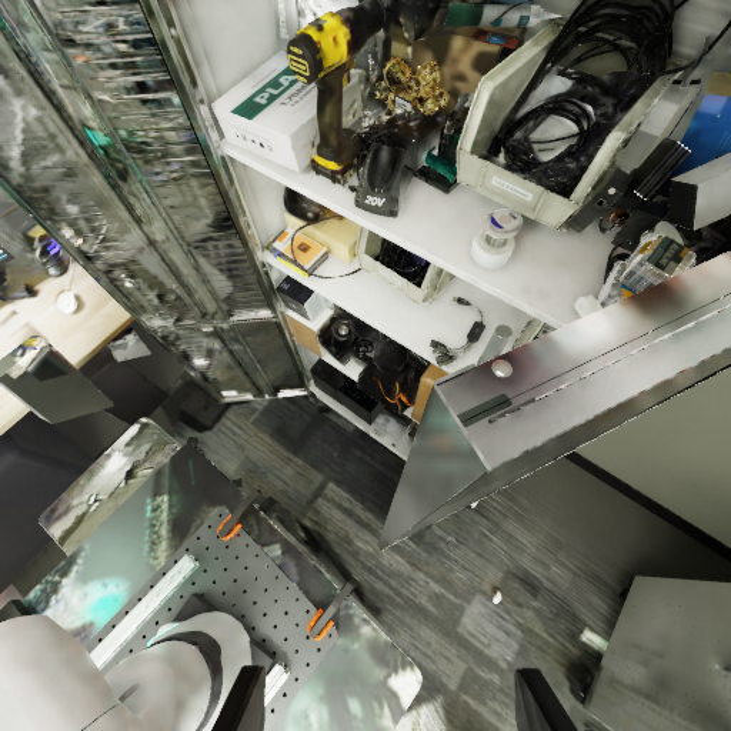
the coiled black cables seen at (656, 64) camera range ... 55 centimetres
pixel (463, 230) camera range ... 66 centimetres
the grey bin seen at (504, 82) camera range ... 56 centimetres
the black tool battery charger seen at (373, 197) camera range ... 66 centimetres
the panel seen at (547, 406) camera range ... 10 centimetres
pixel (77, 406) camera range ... 115 centimetres
